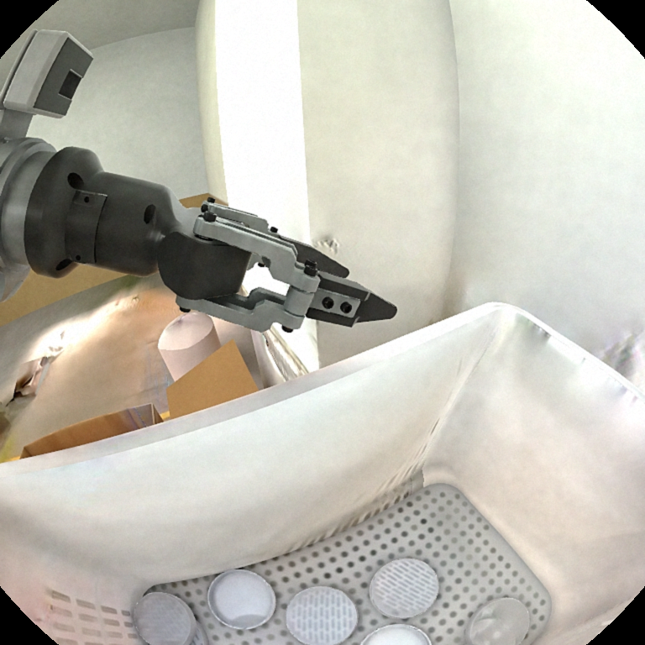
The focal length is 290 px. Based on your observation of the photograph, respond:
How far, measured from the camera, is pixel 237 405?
0.160 m

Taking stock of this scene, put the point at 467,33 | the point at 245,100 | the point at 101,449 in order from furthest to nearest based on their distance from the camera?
the point at 245,100 → the point at 467,33 → the point at 101,449

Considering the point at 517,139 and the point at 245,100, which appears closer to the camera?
the point at 517,139

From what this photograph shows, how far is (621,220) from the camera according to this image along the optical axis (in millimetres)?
164

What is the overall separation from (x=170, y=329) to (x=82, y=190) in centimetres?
142.1

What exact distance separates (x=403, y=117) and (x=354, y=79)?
75 millimetres

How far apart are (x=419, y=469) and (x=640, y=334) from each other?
1.143 ft

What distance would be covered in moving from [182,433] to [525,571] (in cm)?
46.4

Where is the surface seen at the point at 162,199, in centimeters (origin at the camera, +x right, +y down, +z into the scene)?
(-7.2, -5.5, 10.7)

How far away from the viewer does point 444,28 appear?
210mm

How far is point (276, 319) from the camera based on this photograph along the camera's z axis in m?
0.116

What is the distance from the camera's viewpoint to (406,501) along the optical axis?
357mm

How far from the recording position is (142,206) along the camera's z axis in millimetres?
101

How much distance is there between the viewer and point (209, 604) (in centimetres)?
21.7

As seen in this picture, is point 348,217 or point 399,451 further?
point 348,217

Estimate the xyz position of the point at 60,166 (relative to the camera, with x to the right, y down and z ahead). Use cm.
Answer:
(-11.2, -6.7, 7.3)

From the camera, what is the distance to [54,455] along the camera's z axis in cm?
11.2
